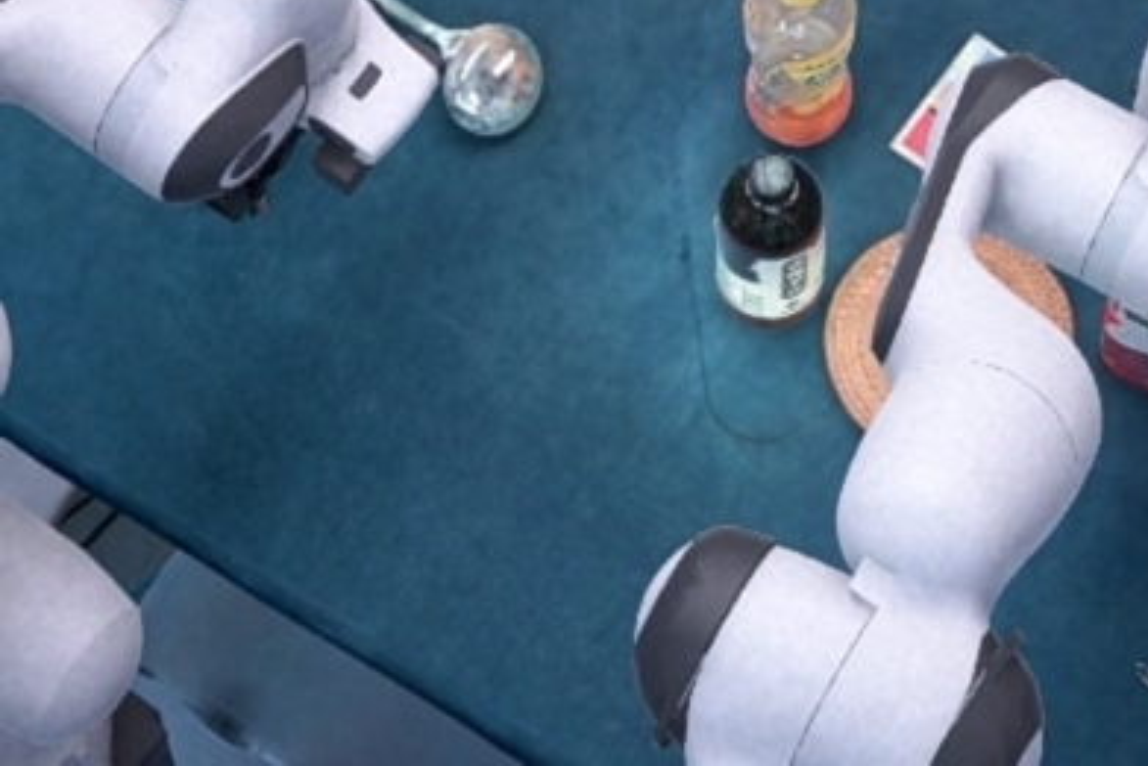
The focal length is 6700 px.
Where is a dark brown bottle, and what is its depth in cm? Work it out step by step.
Pixel: (767, 245)
Opposite edges: (716, 242), (825, 242)
Span in the image = 825 − 716 = 109 px
True span ≈ 6.6 cm
Distance from the camera = focal length × true span / span in the image = 6700 × 6.6 / 109 = 405.7 cm
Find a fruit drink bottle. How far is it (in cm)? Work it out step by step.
Pixel: (782, 68)
Opposite edges: (751, 49), (848, 49)
Span in the image = 848 − 751 = 97 px
True span ≈ 5.9 cm
Distance from the camera = focal length × true span / span in the image = 6700 × 5.9 / 97 = 407.5 cm
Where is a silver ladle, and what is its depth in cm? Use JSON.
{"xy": [503, 86], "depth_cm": 417.3}
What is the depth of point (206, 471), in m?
4.112
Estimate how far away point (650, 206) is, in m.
4.182
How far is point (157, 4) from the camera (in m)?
3.574
